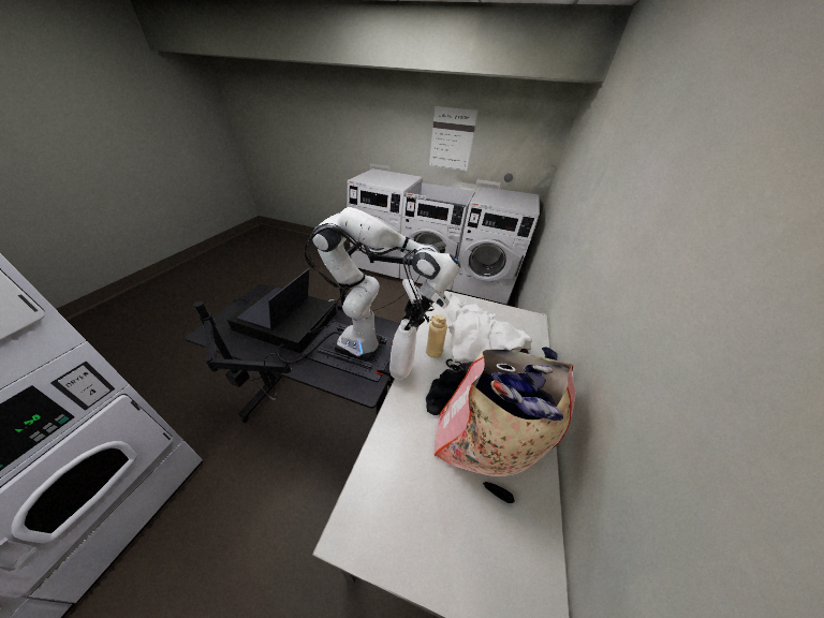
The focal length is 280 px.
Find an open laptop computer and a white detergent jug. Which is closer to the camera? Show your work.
Open laptop computer: at (280, 306), depth ≈ 148.8 cm
White detergent jug: at (405, 339), depth ≈ 118.6 cm
Comparison: 118.6 < 148.8
Closer: white detergent jug
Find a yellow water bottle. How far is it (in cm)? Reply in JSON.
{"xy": [433, 348], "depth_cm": 143.0}
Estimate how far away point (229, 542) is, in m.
1.550
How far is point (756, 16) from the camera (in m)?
0.678
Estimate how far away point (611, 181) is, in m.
1.340
